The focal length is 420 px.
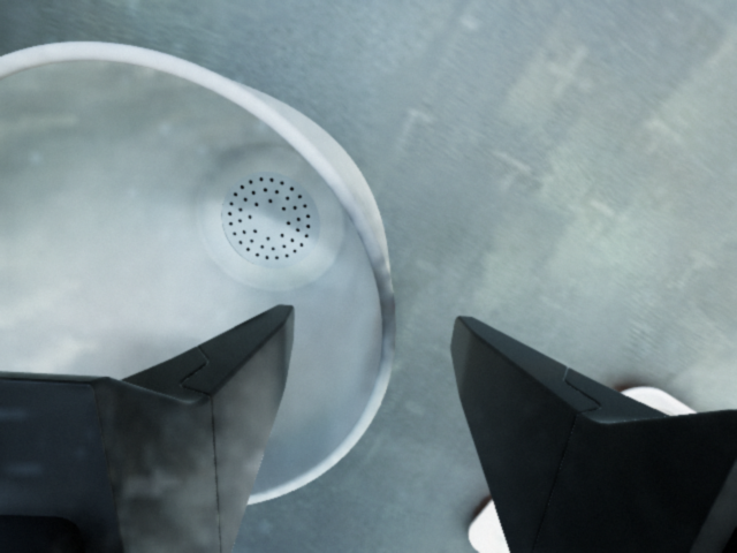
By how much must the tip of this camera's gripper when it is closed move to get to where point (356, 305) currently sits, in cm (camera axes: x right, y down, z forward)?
(-0.6, -0.2, 6.3)

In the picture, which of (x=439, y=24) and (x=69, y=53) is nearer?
(x=69, y=53)

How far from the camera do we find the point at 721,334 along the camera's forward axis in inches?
8.29

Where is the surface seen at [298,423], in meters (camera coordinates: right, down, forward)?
(-0.023, 0.049, 0.141)

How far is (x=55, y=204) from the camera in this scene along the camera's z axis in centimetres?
14.0

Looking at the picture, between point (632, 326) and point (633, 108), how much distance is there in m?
0.105

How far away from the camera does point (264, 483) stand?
0.410ft

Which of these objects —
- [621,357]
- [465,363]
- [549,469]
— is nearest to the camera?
[549,469]

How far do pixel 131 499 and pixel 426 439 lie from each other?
0.751 ft

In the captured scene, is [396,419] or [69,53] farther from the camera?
[396,419]

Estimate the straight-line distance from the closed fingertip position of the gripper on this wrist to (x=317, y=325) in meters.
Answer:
0.085

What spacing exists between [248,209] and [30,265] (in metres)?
0.088

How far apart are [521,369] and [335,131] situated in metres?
0.147

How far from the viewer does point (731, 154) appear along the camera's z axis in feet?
0.591

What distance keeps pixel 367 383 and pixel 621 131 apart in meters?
0.156

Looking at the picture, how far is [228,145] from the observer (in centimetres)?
18.6

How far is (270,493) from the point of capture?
4.77 inches

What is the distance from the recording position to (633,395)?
21.5 centimetres

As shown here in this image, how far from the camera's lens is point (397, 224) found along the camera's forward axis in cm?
20.3

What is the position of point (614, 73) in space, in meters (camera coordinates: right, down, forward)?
(0.101, -0.083, 0.172)

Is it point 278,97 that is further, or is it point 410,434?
point 410,434

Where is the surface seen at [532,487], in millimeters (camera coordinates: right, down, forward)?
(28, 36, 71)

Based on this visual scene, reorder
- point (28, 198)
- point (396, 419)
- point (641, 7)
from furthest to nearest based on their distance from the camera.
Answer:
point (396, 419) > point (641, 7) > point (28, 198)

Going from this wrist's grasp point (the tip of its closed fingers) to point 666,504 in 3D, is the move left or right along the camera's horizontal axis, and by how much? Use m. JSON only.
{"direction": "right", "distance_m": 0.031}

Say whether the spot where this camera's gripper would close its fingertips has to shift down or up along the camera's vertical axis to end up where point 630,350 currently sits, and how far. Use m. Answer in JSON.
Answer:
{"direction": "down", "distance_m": 0.024}

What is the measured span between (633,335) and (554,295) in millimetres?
48

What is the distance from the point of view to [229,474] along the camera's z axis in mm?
68
